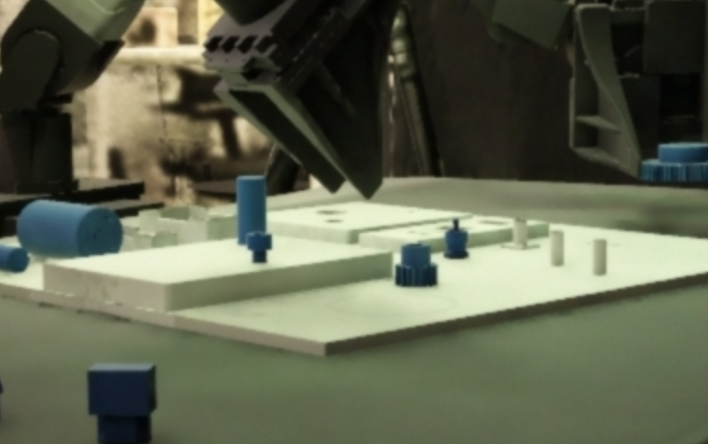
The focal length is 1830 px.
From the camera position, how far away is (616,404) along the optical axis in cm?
68.3

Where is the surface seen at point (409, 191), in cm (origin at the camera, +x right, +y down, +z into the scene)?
(4.5, -2.4, 146.8)

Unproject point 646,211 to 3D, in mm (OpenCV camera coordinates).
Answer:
(210, -7, 1307)

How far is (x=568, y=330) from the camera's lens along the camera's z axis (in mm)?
840

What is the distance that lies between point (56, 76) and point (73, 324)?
1.693ft

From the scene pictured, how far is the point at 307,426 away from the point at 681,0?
0.637m

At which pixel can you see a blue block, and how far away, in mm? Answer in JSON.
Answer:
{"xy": [128, 394], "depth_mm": 627}

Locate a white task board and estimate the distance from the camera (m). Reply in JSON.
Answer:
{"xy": [363, 306], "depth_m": 0.875}

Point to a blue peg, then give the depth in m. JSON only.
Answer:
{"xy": [257, 204], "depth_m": 0.994}

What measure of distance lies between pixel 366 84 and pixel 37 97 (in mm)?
520

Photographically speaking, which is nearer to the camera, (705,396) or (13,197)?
(705,396)

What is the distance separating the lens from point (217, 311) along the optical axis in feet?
2.839

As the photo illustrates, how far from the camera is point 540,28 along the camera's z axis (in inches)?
50.58

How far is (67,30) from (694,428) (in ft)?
2.660

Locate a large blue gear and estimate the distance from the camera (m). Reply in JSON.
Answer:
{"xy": [699, 163], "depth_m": 1.141}

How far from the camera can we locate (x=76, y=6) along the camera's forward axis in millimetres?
1349

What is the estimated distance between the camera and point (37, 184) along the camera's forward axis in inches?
54.03

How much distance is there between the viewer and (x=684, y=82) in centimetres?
122.9

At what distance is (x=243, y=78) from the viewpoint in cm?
87.9

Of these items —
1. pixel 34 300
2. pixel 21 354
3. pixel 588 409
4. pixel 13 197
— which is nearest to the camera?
pixel 588 409

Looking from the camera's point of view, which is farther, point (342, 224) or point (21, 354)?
point (342, 224)
